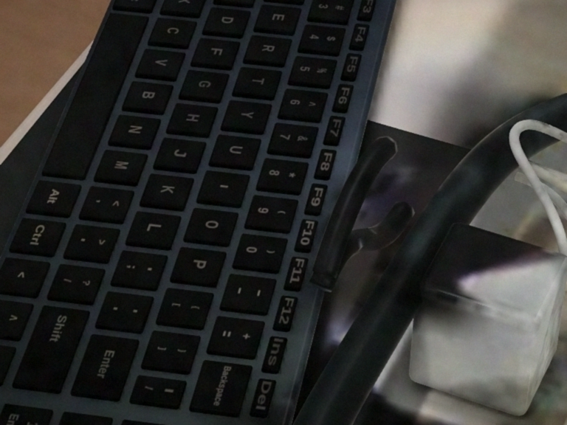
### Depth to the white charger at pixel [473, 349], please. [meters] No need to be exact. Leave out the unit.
0.59

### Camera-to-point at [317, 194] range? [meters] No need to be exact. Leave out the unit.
0.65

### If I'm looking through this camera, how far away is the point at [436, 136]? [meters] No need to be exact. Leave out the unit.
0.70

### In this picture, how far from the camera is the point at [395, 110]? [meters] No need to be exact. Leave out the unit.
0.71

